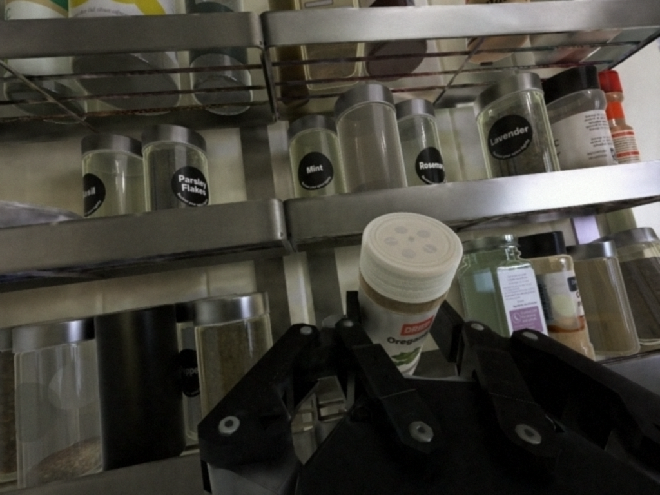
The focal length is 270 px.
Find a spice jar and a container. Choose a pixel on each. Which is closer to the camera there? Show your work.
Spice jar: at (368, 140), depth ≈ 17.6 cm
Container: at (408, 265), depth ≈ 10.7 cm
Comparison: 10.7 < 17.6
Closer: container
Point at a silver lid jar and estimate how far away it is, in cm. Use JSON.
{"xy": [524, 127], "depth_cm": 18.6}
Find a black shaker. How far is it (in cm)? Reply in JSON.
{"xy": [132, 397], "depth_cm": 14.9}
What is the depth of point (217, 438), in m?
0.07
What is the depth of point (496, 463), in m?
0.06
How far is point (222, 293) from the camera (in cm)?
23.0
